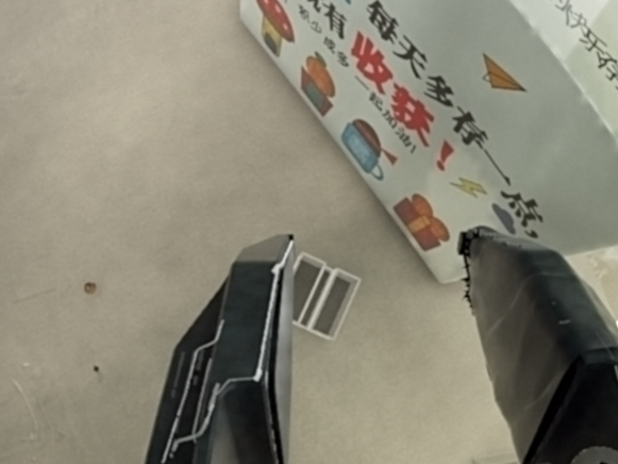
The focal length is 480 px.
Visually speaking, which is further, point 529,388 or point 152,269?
point 152,269

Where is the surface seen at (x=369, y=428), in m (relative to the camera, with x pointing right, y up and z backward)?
(0.027, -0.091, -0.209)

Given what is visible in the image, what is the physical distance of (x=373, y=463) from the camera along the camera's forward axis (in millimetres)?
206

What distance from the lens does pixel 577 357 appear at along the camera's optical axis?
0.056 meters

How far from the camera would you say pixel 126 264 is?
0.684 feet

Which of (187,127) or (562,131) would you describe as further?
(187,127)

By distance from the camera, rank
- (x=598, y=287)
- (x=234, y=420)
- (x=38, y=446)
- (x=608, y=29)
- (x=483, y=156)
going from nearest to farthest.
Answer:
(x=234, y=420), (x=608, y=29), (x=483, y=156), (x=38, y=446), (x=598, y=287)

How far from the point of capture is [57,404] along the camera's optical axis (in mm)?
193

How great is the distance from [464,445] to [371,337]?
7.3 cm

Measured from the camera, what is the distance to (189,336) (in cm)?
7.0

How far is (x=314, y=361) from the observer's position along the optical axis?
21.1 cm

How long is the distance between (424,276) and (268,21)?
14.1cm

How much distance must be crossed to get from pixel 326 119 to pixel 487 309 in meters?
0.154

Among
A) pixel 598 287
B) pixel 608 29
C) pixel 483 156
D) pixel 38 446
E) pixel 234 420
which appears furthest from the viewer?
pixel 598 287

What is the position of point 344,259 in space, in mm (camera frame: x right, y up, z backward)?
(16, -12, -221)

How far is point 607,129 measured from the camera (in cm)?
8.8

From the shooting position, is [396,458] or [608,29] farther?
[396,458]

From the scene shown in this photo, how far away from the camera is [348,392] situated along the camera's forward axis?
21.1 cm

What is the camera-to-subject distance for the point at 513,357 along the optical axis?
0.074m

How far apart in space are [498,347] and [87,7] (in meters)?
0.259

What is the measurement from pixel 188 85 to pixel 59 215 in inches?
3.51

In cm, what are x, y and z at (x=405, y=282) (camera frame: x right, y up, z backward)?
(4.6, -2.4, -22.3)

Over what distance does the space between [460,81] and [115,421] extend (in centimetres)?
19.5
